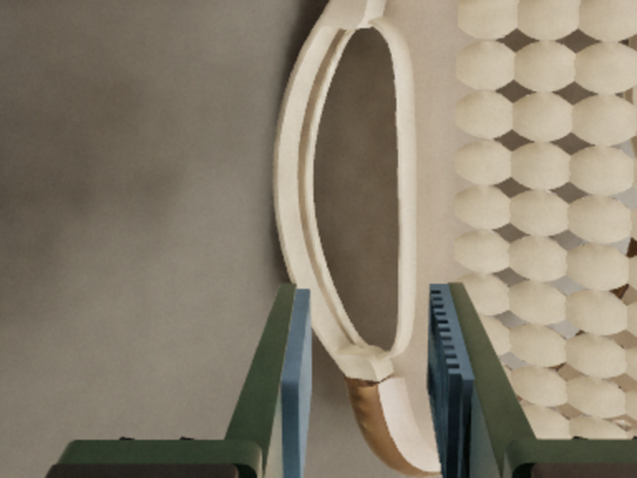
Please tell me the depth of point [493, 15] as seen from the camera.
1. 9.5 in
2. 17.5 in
1. 9.5 in
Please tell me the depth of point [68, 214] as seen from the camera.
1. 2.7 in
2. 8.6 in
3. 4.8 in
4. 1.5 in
2. 8.6 in
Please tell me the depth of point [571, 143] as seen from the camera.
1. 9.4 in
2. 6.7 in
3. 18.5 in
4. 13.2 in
3. 18.5 in
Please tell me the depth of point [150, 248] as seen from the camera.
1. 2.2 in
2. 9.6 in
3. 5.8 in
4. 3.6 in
2. 9.6 in
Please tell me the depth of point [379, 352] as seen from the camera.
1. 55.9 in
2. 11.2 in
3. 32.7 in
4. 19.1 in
2. 11.2 in
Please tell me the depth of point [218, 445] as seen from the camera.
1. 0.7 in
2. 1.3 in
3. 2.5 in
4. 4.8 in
4. 4.8 in
